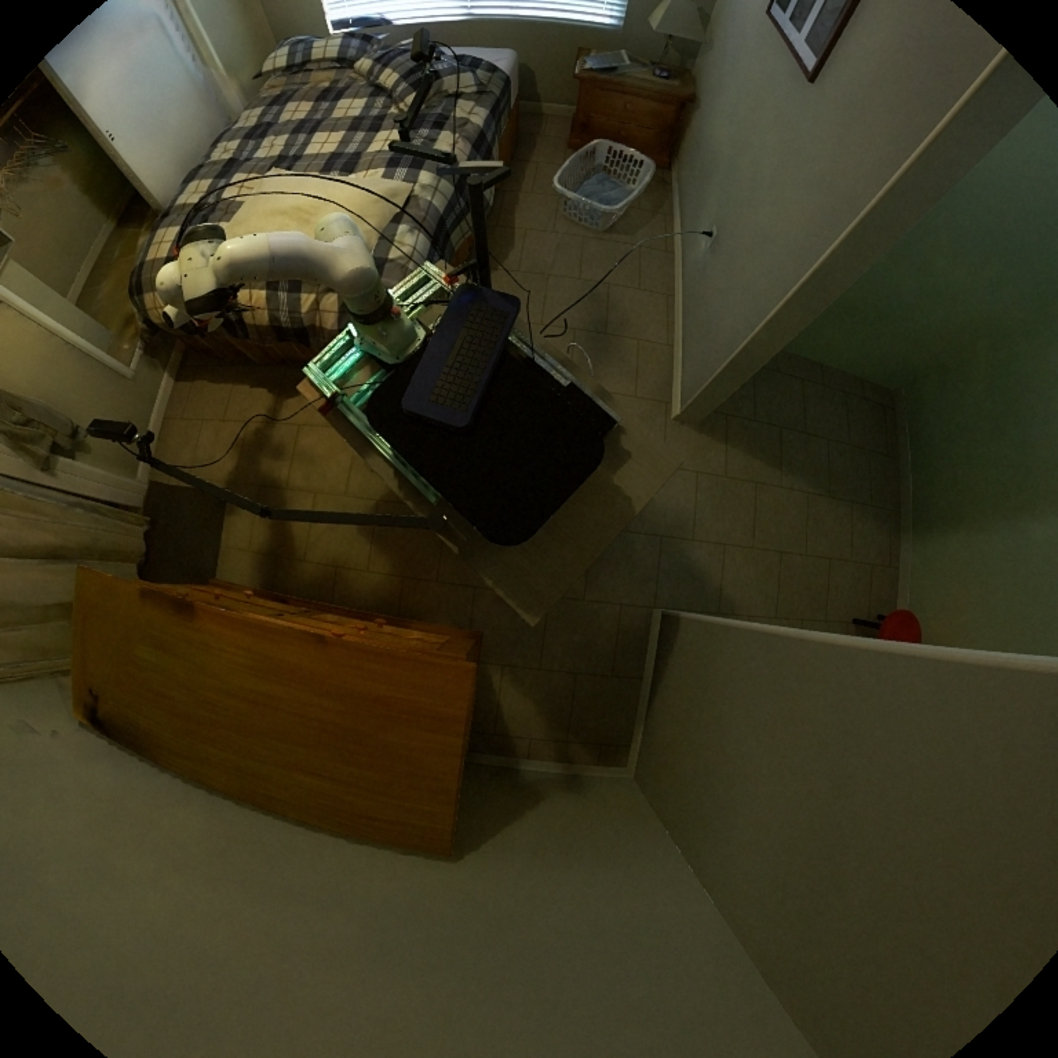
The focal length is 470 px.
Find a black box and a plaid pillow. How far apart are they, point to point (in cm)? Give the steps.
Black box: at (507, 431), depth: about 103.4 cm
Plaid pillow: at (310, 50), depth: about 130.2 cm
Gap across the image: about 253.0 cm
Depth gap = 130.2 - 103.4 = 26.8 cm
Total distance = sqrt(gap across the image^2 + depth gap^2) = sqrt(253.0^2 + 26.8^2) = 254.4 cm
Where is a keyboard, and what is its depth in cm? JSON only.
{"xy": [477, 353], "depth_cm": 103.1}
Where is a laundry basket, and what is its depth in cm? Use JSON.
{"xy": [606, 216], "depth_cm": 197.3}
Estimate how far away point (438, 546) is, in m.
1.917
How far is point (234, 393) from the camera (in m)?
1.971
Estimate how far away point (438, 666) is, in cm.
102.4
